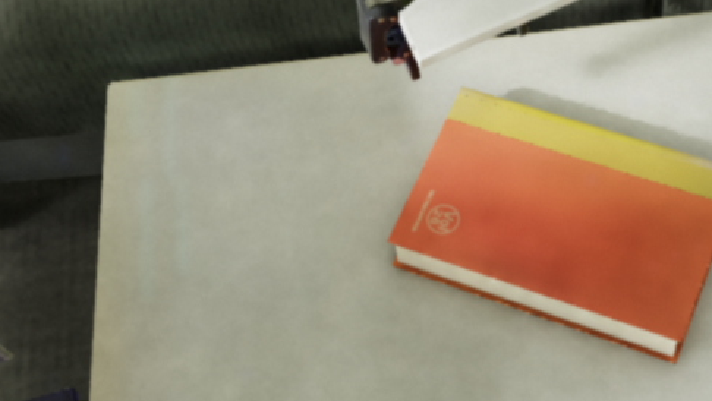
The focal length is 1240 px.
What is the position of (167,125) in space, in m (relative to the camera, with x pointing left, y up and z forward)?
(0.169, 0.068, 1.126)

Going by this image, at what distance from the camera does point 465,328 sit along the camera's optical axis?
0.988m

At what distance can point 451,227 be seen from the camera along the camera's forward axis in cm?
98.6

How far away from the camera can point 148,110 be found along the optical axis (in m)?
1.137

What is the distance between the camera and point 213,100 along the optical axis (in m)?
1.132

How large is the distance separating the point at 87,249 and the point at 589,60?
76.9cm

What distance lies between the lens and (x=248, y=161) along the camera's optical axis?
1094mm

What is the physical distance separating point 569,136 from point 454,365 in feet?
0.688

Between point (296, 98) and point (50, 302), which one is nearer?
point (296, 98)

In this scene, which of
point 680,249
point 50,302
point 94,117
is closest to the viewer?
point 680,249

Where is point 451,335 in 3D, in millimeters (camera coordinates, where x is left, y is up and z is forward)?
(-77, -108, 987)

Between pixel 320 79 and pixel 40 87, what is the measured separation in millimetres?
332

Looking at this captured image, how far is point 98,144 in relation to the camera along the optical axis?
58.98 inches

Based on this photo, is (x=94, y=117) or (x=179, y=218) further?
(x=94, y=117)

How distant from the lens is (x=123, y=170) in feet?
3.638

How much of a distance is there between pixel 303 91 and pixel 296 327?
9.07 inches

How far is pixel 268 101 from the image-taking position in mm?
1122
